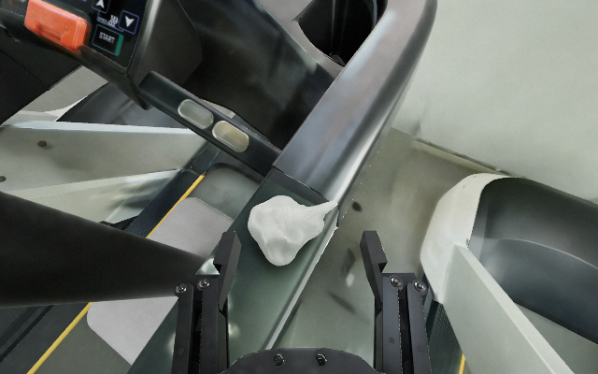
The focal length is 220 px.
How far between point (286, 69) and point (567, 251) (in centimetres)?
142.0

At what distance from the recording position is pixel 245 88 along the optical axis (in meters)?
0.344

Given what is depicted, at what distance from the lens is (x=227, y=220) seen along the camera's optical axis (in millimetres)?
831

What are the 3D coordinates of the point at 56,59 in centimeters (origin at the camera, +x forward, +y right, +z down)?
(57.8, -65.1, -34.2)

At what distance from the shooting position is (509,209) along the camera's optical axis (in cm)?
103.9

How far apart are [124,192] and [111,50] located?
1.004 m

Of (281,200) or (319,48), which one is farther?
(319,48)

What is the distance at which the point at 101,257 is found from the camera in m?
0.335

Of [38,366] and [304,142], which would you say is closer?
[304,142]

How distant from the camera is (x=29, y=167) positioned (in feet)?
2.080

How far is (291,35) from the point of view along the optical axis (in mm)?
308

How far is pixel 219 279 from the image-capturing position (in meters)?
0.102

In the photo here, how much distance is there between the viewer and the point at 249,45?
0.323 m

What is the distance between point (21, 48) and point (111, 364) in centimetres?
109.3

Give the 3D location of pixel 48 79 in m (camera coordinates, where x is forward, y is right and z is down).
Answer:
(0.581, -0.677, -0.291)

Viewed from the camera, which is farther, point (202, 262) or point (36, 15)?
point (202, 262)

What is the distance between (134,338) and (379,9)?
3.434ft

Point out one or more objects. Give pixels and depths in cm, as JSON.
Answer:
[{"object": "black treadmill crossbar", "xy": [182, 100], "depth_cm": 27.8}, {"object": "red emergency stop key", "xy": [58, 19], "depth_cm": 29.3}, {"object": "crumpled white wipe", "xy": [277, 237], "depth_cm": 15.0}]
